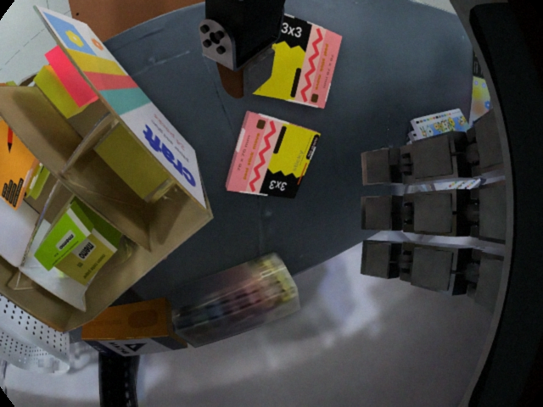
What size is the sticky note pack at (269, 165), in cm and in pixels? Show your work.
Physical size ~ 7.9 cm
Endpoints: (261, 195), (284, 120)
Apparent size = sqrt((284 - 261)**2 + (195 - 120)**2) = 78 px
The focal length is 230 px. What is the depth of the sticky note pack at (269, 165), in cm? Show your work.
Distance = focal length * physical size / apparent size = 230 * 7.9 / 78 = 23.3 cm
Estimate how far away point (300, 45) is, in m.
0.16
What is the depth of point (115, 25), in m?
0.41
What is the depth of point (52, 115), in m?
0.11
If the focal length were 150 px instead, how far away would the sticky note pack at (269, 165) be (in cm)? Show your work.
Distance = focal length * physical size / apparent size = 150 * 7.9 / 78 = 15.2 cm
